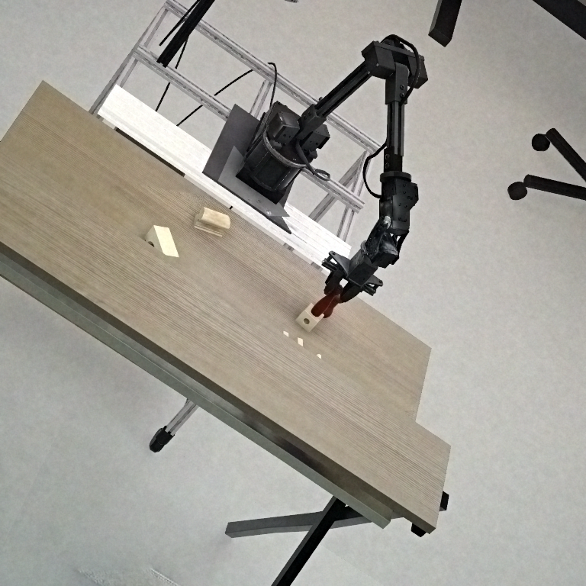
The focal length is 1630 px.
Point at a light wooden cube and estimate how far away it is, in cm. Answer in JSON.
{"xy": [302, 319], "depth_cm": 263.9}
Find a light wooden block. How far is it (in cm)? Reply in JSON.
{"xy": [219, 223], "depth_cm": 265.4}
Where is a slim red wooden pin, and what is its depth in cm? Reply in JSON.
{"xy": [324, 304], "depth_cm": 261.6}
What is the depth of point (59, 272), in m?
2.185
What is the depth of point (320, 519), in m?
2.721
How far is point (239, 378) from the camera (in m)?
2.259
